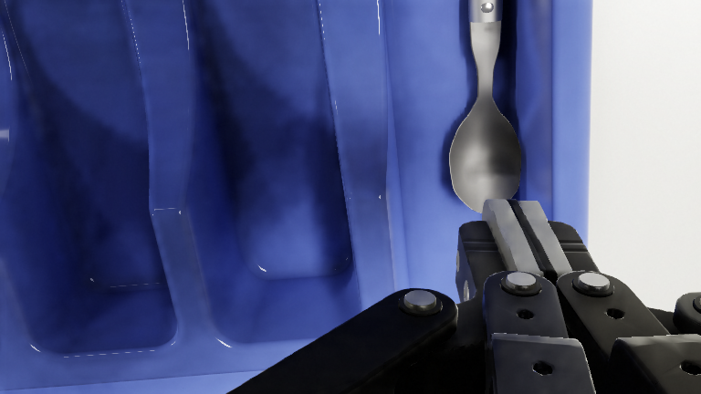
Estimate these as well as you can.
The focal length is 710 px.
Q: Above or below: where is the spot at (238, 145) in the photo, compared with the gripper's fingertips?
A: Above.
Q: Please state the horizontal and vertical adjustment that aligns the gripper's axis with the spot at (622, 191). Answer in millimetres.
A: Right 67 millimetres, down 32 millimetres.
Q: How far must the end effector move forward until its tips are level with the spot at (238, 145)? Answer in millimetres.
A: 109 millimetres.
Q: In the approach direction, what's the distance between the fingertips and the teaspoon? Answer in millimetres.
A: 106 millimetres.
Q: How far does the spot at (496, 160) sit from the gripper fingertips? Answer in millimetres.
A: 108 millimetres.
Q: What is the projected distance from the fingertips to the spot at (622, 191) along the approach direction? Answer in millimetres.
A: 110 millimetres.
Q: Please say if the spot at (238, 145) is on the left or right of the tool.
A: Left.
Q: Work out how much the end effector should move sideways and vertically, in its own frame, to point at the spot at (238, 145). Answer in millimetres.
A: Left 83 millimetres, down 14 millimetres.
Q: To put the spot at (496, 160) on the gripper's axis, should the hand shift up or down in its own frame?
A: Down.
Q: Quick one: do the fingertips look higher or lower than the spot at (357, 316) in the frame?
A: Higher.
